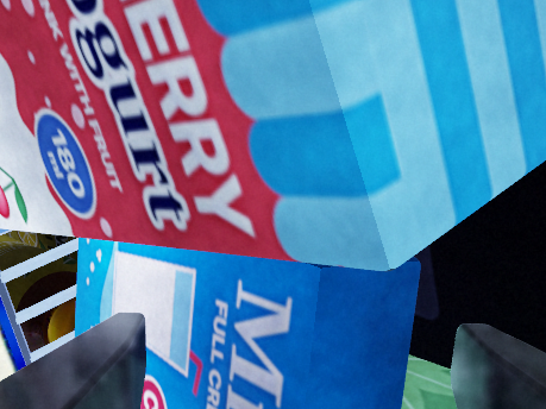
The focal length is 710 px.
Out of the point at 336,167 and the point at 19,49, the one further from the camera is the point at 19,49.
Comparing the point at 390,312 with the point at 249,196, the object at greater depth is the point at 390,312.
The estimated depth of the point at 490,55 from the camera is seven centimetres.
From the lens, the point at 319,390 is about ten centimetres away.
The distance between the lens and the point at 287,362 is ten centimetres.
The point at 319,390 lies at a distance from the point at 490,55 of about five centimetres.
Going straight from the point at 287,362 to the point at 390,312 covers two centimetres.
